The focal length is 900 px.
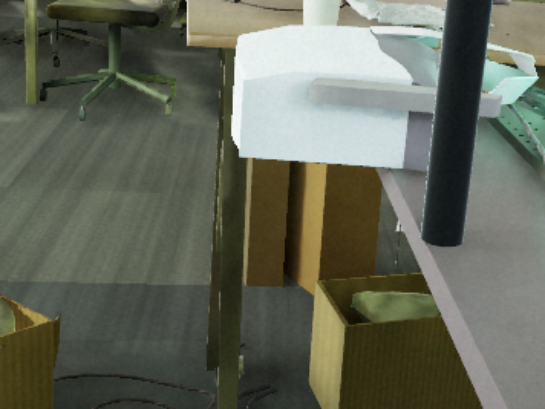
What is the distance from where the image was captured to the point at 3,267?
2567mm

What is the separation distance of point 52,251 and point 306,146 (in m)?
1.935

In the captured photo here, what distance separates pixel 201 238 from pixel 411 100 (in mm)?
2034

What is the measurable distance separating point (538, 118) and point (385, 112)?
0.271 meters

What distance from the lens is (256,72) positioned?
84.6 cm

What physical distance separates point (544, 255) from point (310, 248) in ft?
5.770

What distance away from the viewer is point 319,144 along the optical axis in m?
0.855

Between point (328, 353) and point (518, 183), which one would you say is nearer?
point (518, 183)

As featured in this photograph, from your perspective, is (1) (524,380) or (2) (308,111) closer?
(1) (524,380)

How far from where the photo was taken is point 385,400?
1.865 meters

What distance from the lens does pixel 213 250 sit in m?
1.993

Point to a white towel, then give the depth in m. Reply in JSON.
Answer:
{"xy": [375, 11], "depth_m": 1.504}

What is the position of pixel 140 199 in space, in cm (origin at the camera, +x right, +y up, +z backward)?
(-43.4, 1.9, -308.4)

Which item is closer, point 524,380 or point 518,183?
point 524,380

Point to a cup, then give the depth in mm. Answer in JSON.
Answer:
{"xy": [319, 3], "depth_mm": 1358}

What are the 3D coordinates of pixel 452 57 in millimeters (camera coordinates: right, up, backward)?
(130, 106, -637)

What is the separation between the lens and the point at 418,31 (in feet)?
3.201

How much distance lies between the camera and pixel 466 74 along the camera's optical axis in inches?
25.08

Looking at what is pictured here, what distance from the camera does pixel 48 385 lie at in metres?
1.852
